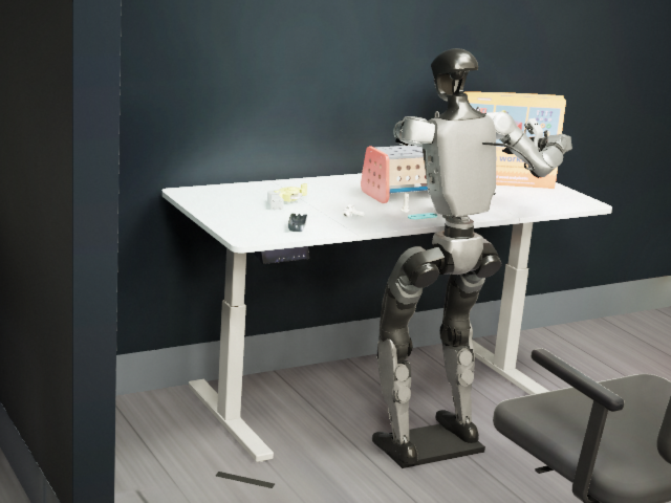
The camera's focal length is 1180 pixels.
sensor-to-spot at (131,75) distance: 3.68 m
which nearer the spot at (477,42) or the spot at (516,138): the spot at (516,138)
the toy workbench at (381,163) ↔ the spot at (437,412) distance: 0.86 m
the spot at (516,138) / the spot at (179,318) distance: 1.32 m
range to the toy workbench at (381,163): 3.83 m
